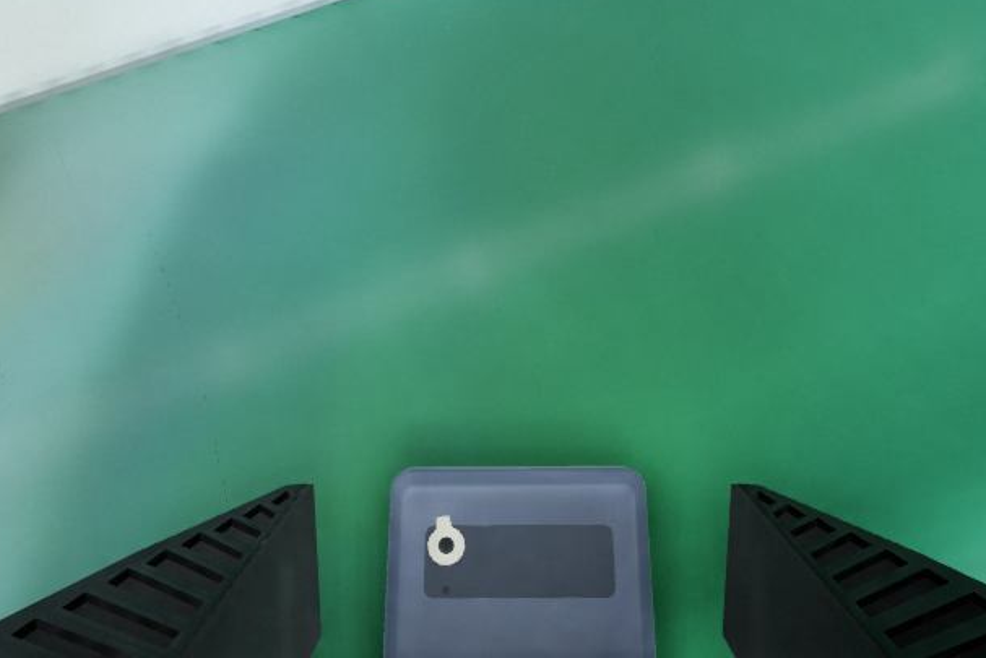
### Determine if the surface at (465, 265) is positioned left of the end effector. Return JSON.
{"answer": true}

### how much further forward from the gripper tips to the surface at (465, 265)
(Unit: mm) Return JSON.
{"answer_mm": 33}

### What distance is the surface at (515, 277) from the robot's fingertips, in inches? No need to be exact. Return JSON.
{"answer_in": 2}

